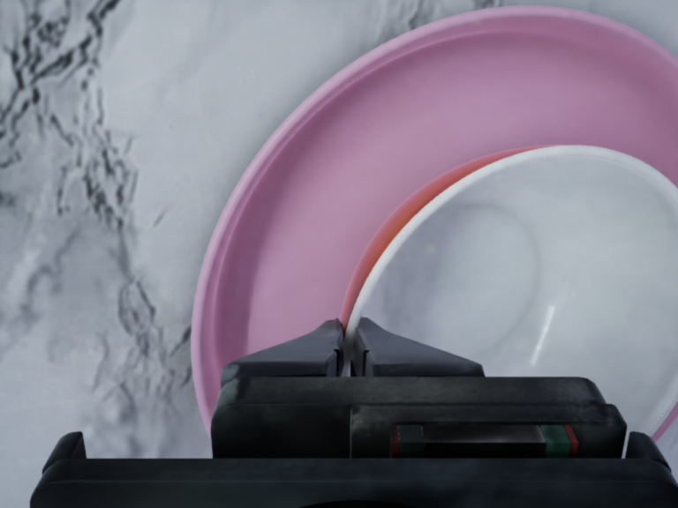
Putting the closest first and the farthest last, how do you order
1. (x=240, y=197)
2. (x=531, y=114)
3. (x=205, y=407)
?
(x=240, y=197) → (x=205, y=407) → (x=531, y=114)

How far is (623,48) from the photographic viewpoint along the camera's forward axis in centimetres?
22.9

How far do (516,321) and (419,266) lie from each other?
0.046m

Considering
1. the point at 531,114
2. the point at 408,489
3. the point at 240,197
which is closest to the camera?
the point at 408,489

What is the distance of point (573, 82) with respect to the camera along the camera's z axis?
0.818 feet

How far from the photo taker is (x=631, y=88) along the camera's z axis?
0.251m

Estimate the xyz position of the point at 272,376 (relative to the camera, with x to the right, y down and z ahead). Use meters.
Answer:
(-0.012, 0.023, 0.139)

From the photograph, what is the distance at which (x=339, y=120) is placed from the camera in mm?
230

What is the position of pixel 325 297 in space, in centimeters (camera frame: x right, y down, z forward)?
(-0.5, 1.5, 25.3)

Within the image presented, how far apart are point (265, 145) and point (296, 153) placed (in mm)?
27

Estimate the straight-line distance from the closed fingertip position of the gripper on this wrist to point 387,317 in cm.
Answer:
3.5

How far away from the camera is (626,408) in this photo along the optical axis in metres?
0.244

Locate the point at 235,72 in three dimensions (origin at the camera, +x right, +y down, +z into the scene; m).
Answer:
(-0.031, -0.054, 0.222)

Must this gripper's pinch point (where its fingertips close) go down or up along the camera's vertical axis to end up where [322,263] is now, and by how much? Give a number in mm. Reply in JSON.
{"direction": "up", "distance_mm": 22}

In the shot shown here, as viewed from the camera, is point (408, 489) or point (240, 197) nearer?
point (408, 489)

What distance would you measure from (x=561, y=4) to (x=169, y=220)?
145 millimetres

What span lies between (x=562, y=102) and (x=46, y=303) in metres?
0.180

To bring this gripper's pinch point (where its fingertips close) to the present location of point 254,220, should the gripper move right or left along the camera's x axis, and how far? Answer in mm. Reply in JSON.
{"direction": "left", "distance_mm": 29}

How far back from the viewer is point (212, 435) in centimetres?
13.2

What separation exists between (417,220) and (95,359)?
12.2cm

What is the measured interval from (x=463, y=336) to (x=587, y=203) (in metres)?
0.063

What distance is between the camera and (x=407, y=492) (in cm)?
11.4

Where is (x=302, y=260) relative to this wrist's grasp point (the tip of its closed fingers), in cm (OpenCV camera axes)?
(-1.5, -2.3, 2.7)

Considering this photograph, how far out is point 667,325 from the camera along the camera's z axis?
0.780 feet

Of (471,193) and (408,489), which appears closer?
(408,489)

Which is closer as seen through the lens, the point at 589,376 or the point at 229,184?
the point at 229,184

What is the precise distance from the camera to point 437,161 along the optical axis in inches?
9.73
